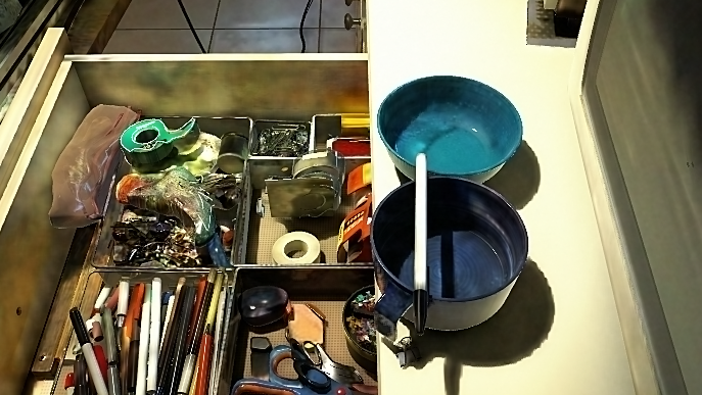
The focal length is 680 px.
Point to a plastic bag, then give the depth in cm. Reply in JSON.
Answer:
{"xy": [94, 138], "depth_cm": 77.0}

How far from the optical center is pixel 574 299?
0.49 m

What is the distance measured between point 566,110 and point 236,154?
374 millimetres

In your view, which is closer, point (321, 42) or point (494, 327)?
point (494, 327)

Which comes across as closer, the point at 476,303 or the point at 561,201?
the point at 476,303

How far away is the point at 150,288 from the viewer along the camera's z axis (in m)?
0.69

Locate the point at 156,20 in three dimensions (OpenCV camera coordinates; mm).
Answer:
(-660, -601, 2284)

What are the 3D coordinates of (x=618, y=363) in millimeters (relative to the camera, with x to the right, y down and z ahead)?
(179, 111, 457)

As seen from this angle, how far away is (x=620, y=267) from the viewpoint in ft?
1.47

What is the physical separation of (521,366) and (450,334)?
0.05 meters

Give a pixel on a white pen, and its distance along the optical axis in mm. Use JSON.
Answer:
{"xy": [421, 200], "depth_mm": 473}

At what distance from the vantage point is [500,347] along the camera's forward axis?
1.525 feet

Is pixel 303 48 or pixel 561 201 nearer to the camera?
pixel 561 201

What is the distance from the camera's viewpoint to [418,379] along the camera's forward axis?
450 millimetres

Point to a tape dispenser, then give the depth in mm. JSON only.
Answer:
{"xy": [153, 140], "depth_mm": 771}

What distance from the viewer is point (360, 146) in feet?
2.66

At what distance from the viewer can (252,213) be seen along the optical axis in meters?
0.80

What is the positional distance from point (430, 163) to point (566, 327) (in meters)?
0.17

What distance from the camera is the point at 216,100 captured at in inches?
32.40

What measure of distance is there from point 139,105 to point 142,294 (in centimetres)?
26.3
